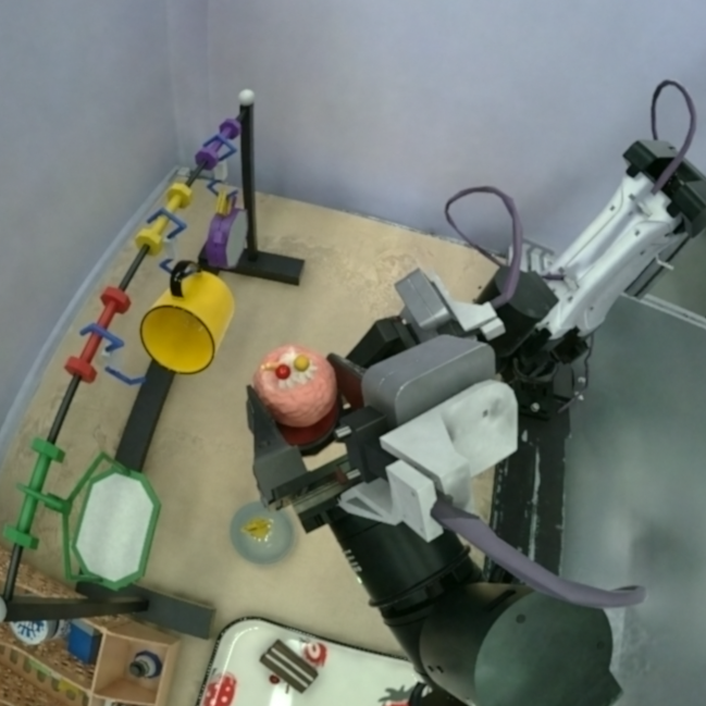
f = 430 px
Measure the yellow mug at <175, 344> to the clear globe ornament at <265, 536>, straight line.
24.3cm
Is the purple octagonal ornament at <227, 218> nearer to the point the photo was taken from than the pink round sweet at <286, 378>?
no
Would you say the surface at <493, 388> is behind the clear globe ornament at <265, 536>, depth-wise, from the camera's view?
no
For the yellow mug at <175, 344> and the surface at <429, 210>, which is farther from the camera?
the surface at <429, 210>
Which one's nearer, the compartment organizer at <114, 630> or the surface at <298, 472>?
the surface at <298, 472>
